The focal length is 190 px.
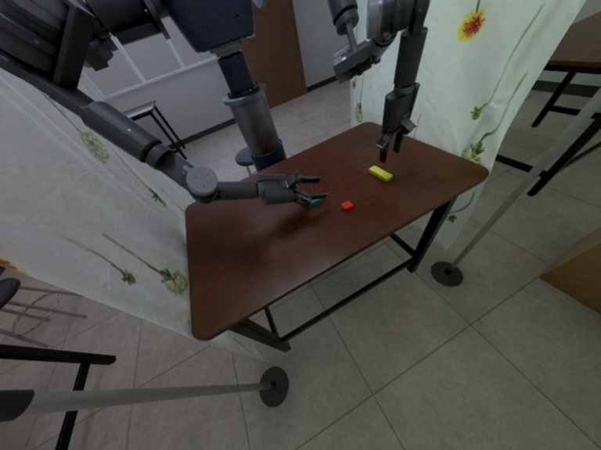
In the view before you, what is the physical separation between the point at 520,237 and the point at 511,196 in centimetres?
83.9

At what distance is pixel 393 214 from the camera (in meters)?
0.566

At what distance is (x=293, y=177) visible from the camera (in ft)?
1.668

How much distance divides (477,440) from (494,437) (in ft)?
0.212

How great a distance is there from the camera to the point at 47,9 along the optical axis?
0.890ft

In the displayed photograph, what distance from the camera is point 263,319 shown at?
1180mm

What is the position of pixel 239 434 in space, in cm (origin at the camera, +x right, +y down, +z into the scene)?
(-28.4, 98.5, 87.5)

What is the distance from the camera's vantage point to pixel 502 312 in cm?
94.7

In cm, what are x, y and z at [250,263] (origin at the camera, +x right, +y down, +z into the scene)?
(-15.3, 11.8, 56.7)

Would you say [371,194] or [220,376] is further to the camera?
[220,376]

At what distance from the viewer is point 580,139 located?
1014mm

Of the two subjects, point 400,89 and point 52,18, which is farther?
point 400,89

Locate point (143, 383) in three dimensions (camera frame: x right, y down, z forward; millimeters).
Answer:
(-925, 935, 1101)

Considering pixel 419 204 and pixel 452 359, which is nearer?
pixel 419 204

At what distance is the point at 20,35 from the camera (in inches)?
10.70

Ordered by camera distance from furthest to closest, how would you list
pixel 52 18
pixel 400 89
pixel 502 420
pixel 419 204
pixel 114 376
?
1. pixel 114 376
2. pixel 502 420
3. pixel 419 204
4. pixel 400 89
5. pixel 52 18

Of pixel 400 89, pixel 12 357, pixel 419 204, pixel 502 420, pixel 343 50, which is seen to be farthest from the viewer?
pixel 12 357

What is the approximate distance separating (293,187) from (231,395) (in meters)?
1.142

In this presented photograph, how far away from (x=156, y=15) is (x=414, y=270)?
1.520 meters

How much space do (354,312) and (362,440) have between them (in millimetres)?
505

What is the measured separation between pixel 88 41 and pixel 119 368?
169.6cm

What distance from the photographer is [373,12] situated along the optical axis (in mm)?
342

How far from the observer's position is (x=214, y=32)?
0.565 metres
